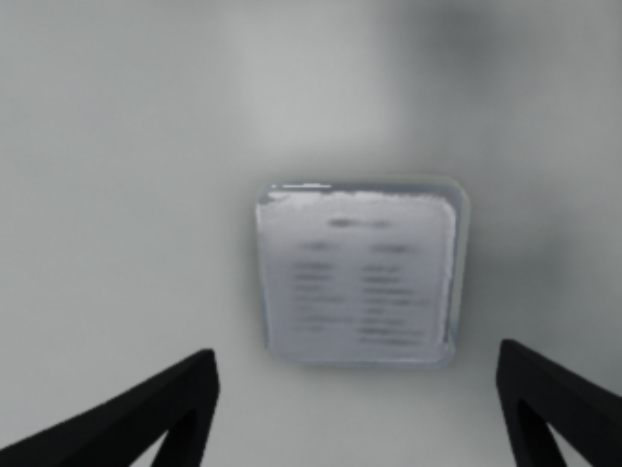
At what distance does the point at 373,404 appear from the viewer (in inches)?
7.21

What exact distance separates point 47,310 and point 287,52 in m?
0.146

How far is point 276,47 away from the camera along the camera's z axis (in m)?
0.137

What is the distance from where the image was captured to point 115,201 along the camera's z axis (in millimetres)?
166

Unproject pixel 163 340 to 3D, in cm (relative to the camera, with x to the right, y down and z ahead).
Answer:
(-6.1, 4.5, 18.6)

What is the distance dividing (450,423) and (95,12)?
0.210 meters

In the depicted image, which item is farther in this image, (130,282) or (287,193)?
(130,282)

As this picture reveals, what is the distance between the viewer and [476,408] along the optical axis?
176 mm

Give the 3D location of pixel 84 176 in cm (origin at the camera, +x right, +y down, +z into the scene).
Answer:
(-8.2, -2.1, 16.5)

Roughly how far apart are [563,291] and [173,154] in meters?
0.157

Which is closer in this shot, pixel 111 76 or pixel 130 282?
pixel 111 76

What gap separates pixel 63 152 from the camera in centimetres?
16.2

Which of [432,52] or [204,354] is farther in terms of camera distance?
[432,52]

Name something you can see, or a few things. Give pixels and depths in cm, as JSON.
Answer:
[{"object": "clear case", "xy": [461, 202], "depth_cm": 12.8}, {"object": "white printed card", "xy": [339, 269], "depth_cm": 14.0}]

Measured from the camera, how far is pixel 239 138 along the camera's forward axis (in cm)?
15.0

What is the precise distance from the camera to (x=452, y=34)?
0.416ft

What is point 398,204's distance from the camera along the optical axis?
129 mm

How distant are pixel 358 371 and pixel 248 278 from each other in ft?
0.203
